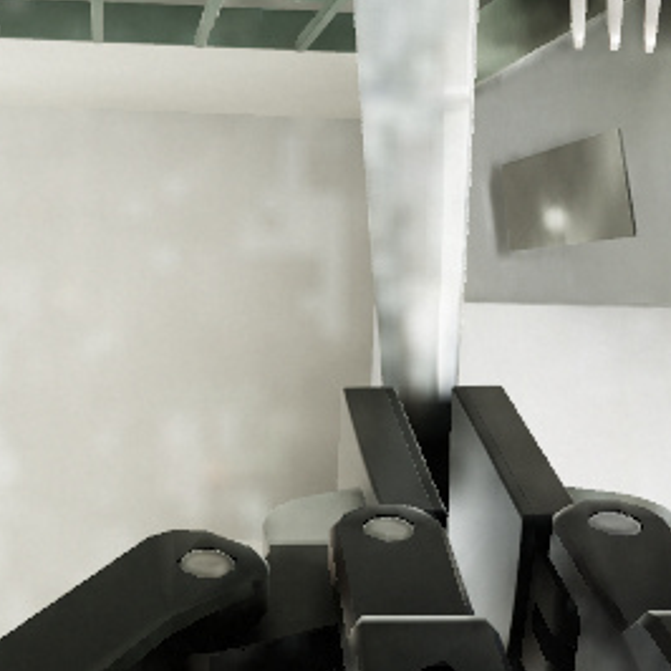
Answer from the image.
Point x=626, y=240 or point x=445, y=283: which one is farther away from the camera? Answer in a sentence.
Comparing point x=626, y=240 with point x=445, y=283, the object at greater depth is point x=626, y=240.

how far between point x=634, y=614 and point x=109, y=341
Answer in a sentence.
Point x=109, y=341 lies at a distance from point x=634, y=614 of about 1.841 m.

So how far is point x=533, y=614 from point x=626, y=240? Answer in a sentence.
The direct distance between point x=533, y=614 and point x=626, y=240 works out to 0.715 m.

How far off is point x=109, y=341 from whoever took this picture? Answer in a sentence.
Point x=109, y=341 is at a depth of 1.918 m.

